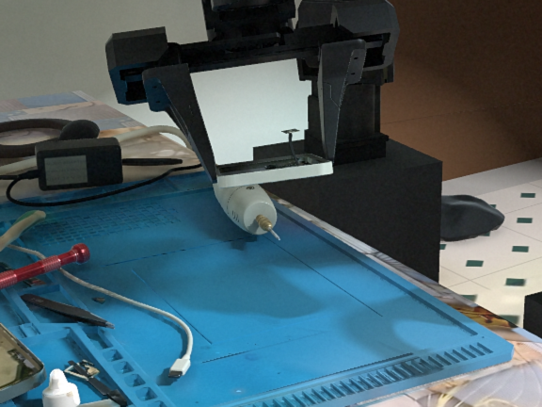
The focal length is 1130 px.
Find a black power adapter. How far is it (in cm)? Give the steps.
Pixel: (71, 170)
Edge pixels: (36, 167), (122, 160)
Apparent size = sqrt((122 - 36)^2 + (167 - 160)^2) = 86 px
Real size: about 7.5 cm
Depth = focal length * real size / apparent size = 1130 * 7.5 / 86 = 98.5 cm
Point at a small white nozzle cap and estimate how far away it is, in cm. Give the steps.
Pixel: (65, 395)
Edge pixels: (46, 388), (76, 388)
Apparent size = 76 - 46 = 30 px
Real size: about 1.7 cm
Depth = focal length * real size / apparent size = 1130 * 1.7 / 30 = 64.0 cm
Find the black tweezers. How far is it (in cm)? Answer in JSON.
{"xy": [86, 315], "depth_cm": 73.9}
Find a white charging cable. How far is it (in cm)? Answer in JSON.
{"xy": [183, 366], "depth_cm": 67.4}
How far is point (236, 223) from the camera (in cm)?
90.2
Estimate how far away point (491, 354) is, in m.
0.704
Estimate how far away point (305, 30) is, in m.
0.746
